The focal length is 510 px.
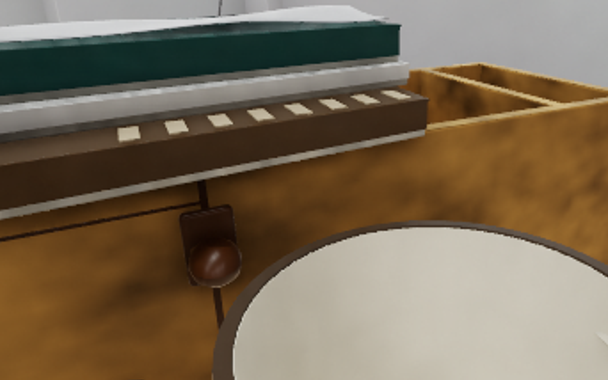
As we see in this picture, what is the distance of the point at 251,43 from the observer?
0.532ft

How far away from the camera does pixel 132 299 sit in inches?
6.44

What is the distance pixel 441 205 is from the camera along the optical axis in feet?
0.626

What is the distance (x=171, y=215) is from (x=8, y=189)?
0.044m

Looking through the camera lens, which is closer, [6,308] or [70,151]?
[70,151]

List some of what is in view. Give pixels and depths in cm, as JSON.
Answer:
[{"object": "white book", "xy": [100, 110], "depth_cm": 14.5}]

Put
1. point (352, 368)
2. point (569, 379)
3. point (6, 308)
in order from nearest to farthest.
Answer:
point (569, 379), point (352, 368), point (6, 308)

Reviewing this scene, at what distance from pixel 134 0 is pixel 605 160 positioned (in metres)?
1.547

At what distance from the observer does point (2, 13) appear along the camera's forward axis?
140.0 cm

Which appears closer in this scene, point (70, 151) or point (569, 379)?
point (569, 379)

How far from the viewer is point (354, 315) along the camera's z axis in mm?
123

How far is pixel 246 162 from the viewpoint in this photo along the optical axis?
0.144 metres

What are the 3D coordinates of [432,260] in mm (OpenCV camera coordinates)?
(32, 17, 121)

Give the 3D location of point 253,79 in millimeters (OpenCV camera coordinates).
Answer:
(-15, -36, 166)

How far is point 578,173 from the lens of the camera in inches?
8.29

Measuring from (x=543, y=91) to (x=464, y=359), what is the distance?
0.188 m

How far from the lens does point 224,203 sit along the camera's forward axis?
162mm
